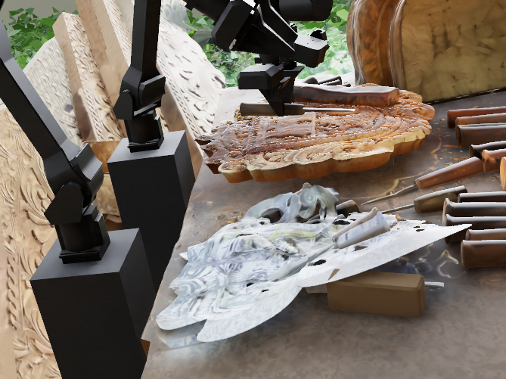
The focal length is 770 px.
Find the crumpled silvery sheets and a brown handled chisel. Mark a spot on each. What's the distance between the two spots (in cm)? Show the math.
Crumpled silvery sheets: at (305, 201), depth ≈ 108.6 cm
Brown handled chisel: at (475, 164), depth ≈ 117.4 cm
Gap across the image ≈ 27.6 cm
Depth gap = 117.4 - 108.6 = 8.8 cm
Total distance = √(gap across the image² + depth gap²) = √(27.6² + 8.8²) = 29.0 cm
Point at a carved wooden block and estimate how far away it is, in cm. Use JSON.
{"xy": [113, 88], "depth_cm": 319.1}
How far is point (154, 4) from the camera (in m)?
1.40
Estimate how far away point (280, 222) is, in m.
1.09
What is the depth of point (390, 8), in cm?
147.3
